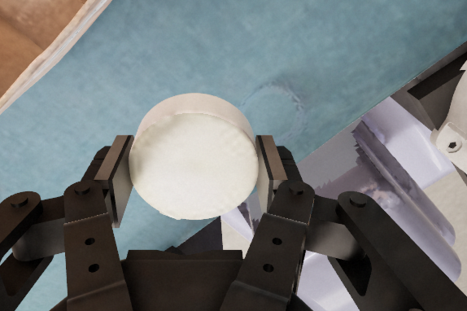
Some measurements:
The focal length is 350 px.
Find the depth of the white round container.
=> 5.6 inches
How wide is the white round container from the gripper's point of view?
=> 2.1 inches
